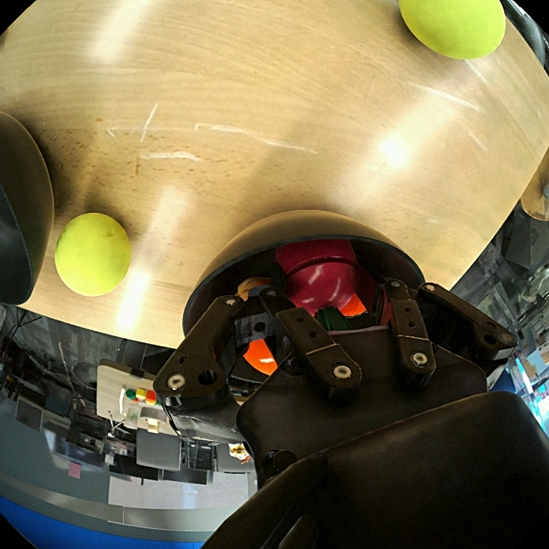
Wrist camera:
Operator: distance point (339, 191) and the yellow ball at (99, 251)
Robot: Measured point to point, point (339, 191) and the yellow ball at (99, 251) are 16.4 centimetres apart.
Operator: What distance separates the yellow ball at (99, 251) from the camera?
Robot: The camera is separated from the yellow ball at (99, 251) by 12.8 centimetres.
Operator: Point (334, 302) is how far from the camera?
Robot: The z-distance from the camera to point (334, 302) is 13.6 centimetres.
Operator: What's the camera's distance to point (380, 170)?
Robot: Looking through the camera, point (380, 170) is about 15.2 centimetres away.
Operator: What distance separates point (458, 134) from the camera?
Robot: The z-distance from the camera to point (458, 134) is 12.8 centimetres.
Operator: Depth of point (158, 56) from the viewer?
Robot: The camera sees point (158, 56) at a depth of 9.2 centimetres.
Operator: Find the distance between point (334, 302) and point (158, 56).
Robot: The 3D distance between point (334, 302) and point (158, 56) comes to 17.5 centimetres.
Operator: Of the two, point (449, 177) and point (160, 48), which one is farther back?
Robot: From the camera's viewpoint, the farther of point (449, 177) and point (160, 48) is point (449, 177).
